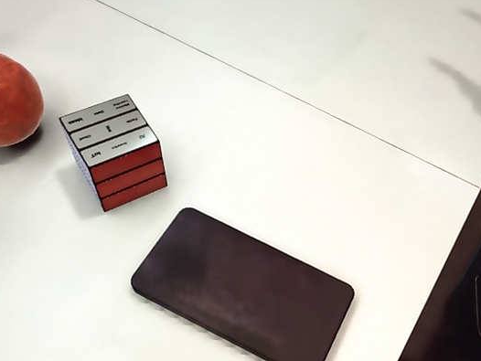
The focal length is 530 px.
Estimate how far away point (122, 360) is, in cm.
38.2
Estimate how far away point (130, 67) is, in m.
0.527
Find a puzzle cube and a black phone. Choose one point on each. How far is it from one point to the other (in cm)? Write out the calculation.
Puzzle cube: at (127, 158), depth ≈ 40.6 cm
Black phone: at (261, 285), depth ≈ 41.3 cm
Offset across the image ≈ 14.0 cm
Depth offset = 41.3 − 40.6 = 0.7 cm
Total distance = √(offset across the image² + depth offset²) = √(14.0² + 0.7²) = 14.0 cm
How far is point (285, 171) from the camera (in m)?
0.484
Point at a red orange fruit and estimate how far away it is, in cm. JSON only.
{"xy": [8, 91], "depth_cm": 41.6}
